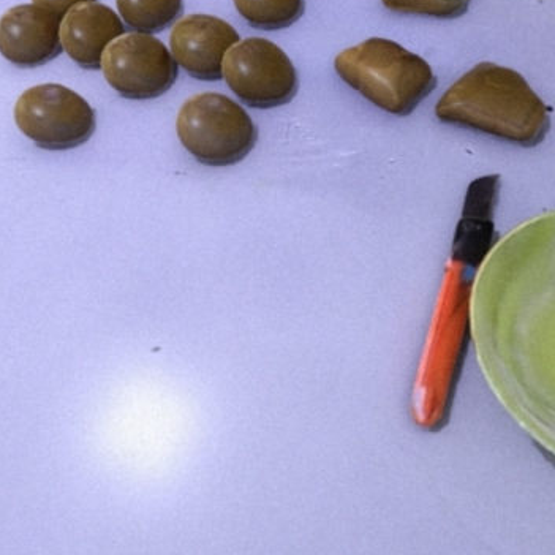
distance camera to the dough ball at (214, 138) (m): 0.438
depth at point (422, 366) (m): 0.363
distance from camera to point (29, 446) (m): 0.381
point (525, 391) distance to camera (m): 0.347
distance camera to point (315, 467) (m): 0.358
